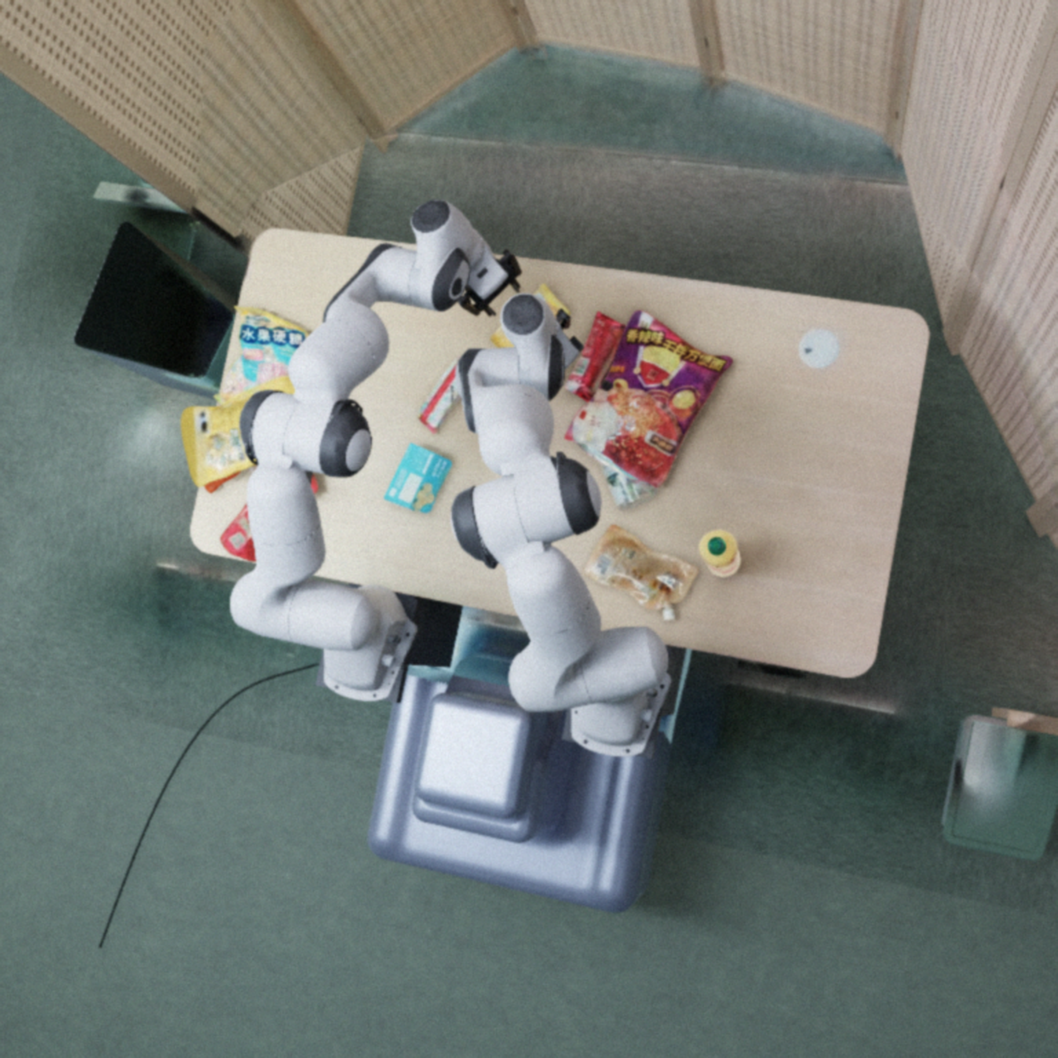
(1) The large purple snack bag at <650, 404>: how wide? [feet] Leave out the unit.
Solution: 0.6
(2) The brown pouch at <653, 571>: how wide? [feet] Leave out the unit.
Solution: 0.3
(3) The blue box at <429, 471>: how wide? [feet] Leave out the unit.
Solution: 0.3
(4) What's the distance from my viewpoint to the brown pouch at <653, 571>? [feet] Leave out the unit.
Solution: 7.6
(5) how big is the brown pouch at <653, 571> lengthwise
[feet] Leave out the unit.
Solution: 0.6
